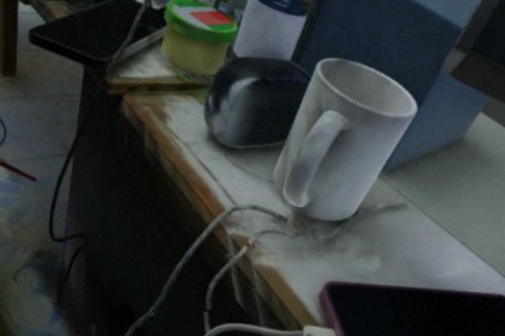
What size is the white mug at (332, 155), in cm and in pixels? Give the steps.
True size ~ 12.8 cm
Opposite edges: (304, 213), (375, 70)
Size in the image = sqrt((375 - 304)**2 + (213 - 70)**2) = 160 px
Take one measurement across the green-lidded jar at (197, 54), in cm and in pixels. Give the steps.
True size ~ 6.2 cm
Opposite edges: (162, 43), (223, 62)
Size in the image = sqrt((223 - 162)**2 + (62 - 43)**2) = 64 px
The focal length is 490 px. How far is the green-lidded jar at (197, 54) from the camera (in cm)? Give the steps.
Distance from the camera = focal length * true size / size in the image = 490 * 6.2 / 64 = 47.5 cm
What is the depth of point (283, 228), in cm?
36.3
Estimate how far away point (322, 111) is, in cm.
33.9
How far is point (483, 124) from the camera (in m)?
0.693
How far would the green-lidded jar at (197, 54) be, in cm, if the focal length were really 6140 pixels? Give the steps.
Distance from the camera = focal length * true size / size in the image = 6140 * 6.2 / 64 = 594.8 cm
